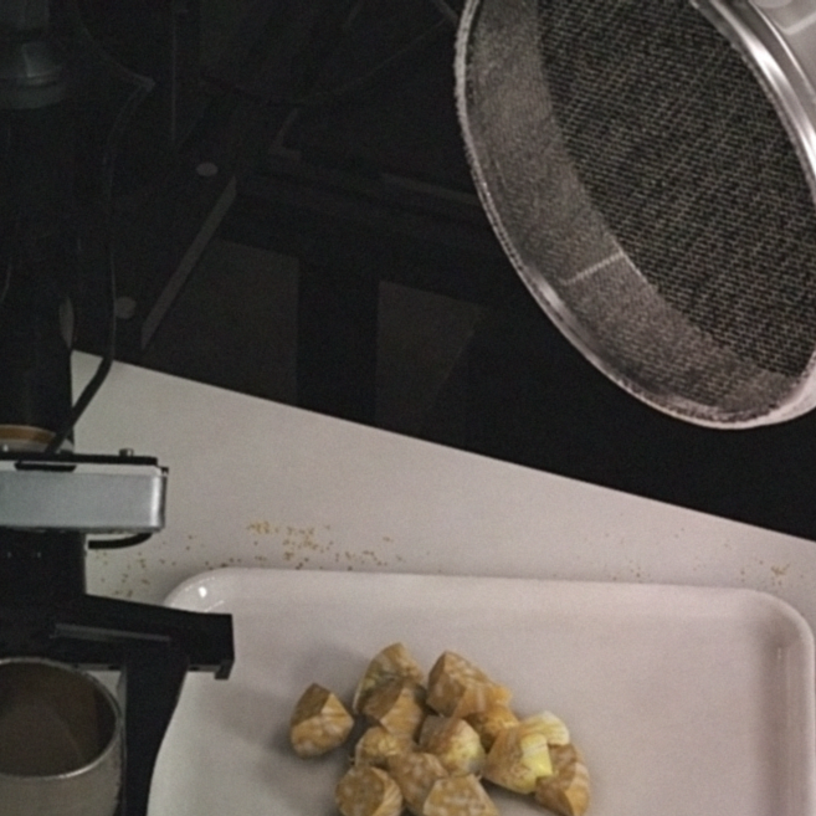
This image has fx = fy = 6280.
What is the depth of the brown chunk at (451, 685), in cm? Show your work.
True size ≈ 2.9 cm
Endpoints: (429, 670), (488, 710)
Size in the image = √((488 − 429)² + (710 − 670)²) = 71 px
Distance = focal length × true size / size in the image = 6280 × 2.9 / 71 = 256.5 cm
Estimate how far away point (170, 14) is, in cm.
261.5
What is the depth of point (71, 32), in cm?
259.9
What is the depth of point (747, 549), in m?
2.55
